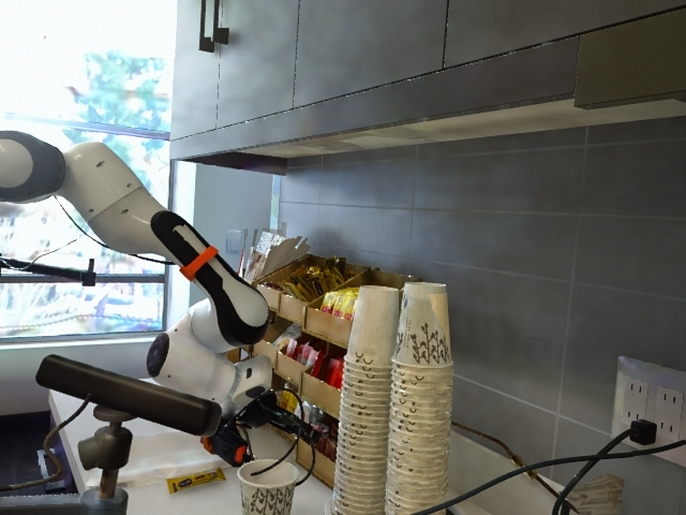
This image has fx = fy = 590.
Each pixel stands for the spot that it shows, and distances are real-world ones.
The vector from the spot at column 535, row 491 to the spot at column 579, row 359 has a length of 0.227 meters.
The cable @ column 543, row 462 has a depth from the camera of 0.722 meters.
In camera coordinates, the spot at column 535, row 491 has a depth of 0.937 meters.
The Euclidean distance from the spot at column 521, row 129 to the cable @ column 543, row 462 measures 0.517 meters.
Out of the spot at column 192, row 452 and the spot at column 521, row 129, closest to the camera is the spot at column 521, row 129.
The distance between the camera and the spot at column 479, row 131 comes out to 1.008 meters.
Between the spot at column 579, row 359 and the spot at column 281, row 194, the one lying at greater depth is the spot at column 281, row 194.
